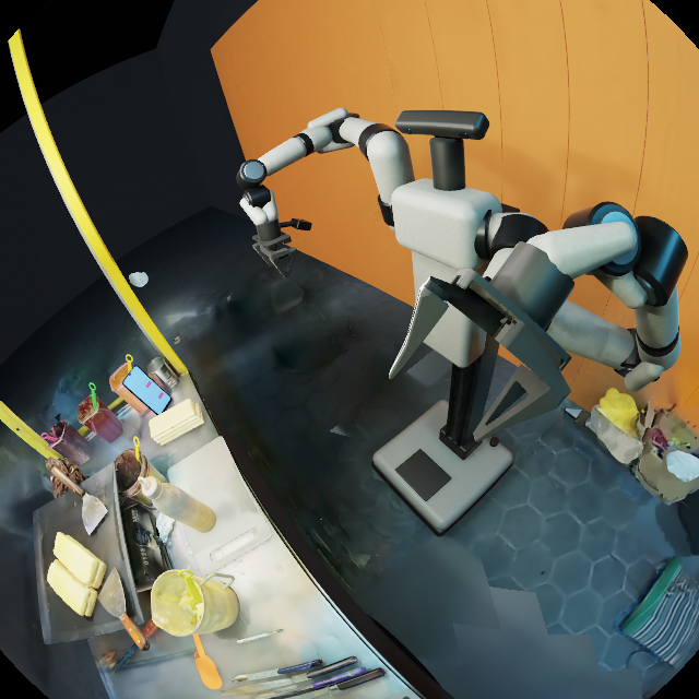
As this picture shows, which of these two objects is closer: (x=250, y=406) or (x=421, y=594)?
(x=421, y=594)

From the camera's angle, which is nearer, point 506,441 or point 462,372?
point 462,372

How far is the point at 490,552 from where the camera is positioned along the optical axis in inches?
43.26

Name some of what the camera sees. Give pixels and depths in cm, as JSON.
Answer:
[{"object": "slim utensil", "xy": [272, 672], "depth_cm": 36.3}, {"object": "yellowish plastic jug", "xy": [222, 609], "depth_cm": 41.0}, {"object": "orange spatula", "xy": [204, 662], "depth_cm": 37.4}, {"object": "squeeze bottle", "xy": [170, 495], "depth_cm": 49.8}, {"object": "yellow block", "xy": [76, 582], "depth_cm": 36.2}, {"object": "cutting board", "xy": [229, 498], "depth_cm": 65.7}]

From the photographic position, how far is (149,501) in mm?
634

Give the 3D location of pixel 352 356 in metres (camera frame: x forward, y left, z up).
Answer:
(2.084, -0.018, -0.047)

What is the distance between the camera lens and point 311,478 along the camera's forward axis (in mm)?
1525

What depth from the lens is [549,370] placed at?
7.71 inches

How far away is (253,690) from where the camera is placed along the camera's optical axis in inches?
13.10

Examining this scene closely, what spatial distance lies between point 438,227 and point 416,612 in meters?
1.39

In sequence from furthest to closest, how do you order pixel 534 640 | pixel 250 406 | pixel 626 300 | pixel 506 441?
1. pixel 250 406
2. pixel 506 441
3. pixel 534 640
4. pixel 626 300

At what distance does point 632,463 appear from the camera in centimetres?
114.5

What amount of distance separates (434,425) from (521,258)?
129.9cm

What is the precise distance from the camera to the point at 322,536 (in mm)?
1301

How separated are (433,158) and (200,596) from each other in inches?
35.33

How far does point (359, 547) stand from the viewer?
1.24 m

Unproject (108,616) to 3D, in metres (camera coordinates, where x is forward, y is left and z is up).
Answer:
(0.345, 0.493, -0.546)

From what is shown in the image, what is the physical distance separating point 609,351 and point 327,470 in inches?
56.19
